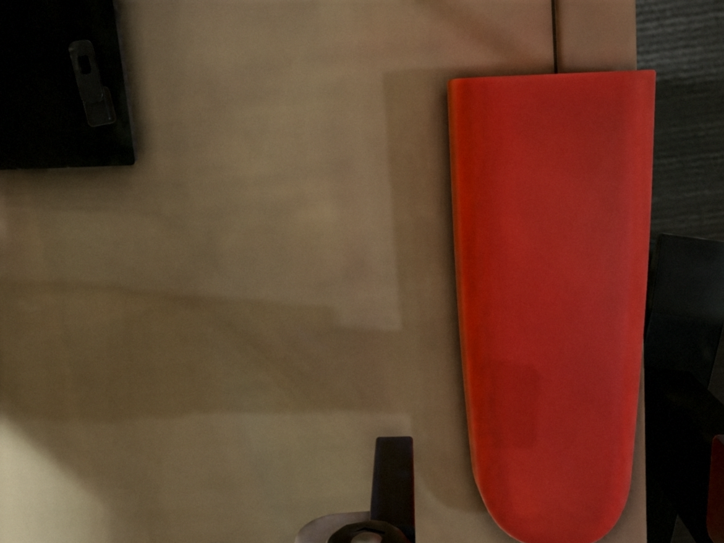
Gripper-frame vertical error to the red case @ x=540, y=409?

3 millimetres up

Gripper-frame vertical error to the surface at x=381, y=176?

55 millimetres up

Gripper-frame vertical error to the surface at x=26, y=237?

40 millimetres up

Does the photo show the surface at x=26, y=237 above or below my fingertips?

above

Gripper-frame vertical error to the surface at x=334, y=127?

67 millimetres up

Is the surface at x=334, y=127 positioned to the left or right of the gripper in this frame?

left

